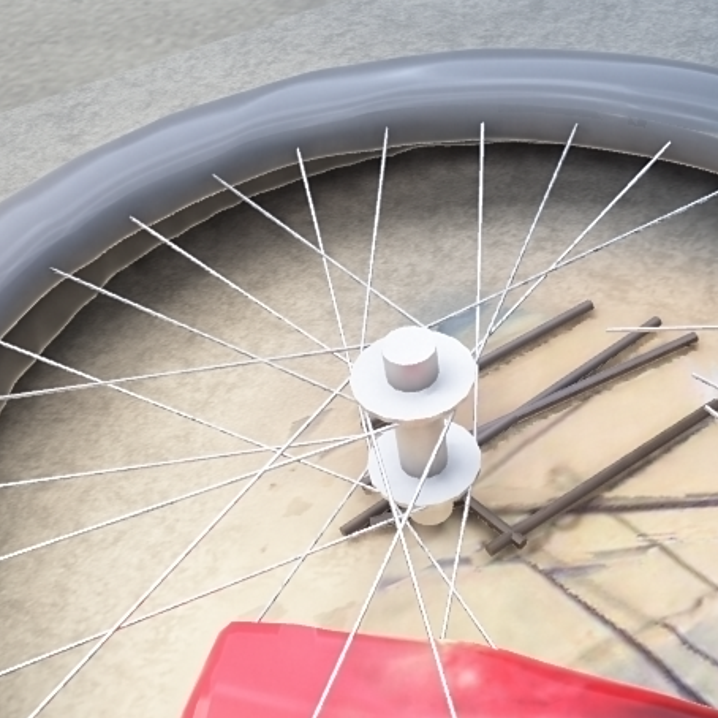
How much distance separates the camera from the dark thin rod at (562,386) in mm? 534
Is the distance from the camera to pixel (440,709) greater than the distance to pixel (434,389)? Answer yes or no. No
Determine whether pixel (249,27) is positioned farther from the camera than pixel (451,393). Answer yes or no. Yes
